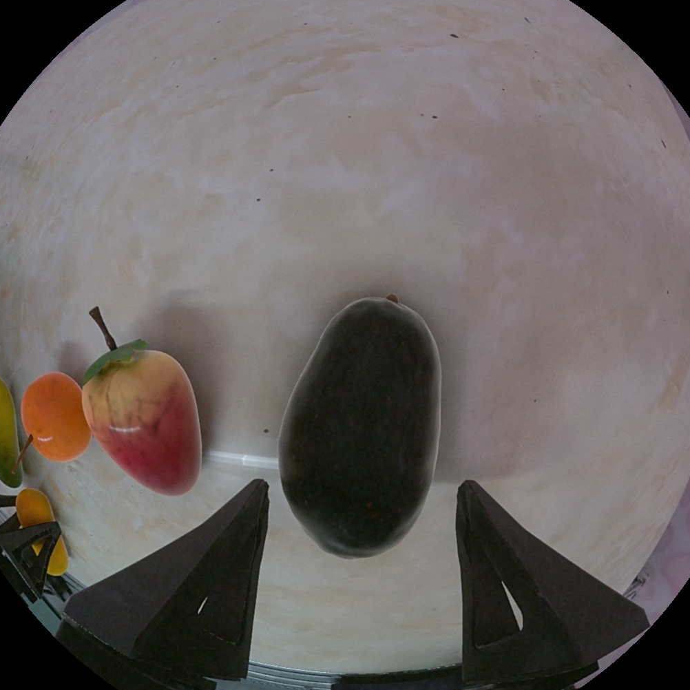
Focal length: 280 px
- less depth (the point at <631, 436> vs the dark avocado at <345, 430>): the dark avocado at <345, 430>
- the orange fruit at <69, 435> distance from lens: 9.0 cm
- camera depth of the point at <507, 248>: 9.8 cm
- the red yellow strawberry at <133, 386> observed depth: 7.2 cm
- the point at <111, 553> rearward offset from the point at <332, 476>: 7.0 cm
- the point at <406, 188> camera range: 9.8 cm
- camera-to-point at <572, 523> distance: 11.0 cm
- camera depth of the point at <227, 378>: 10.9 cm
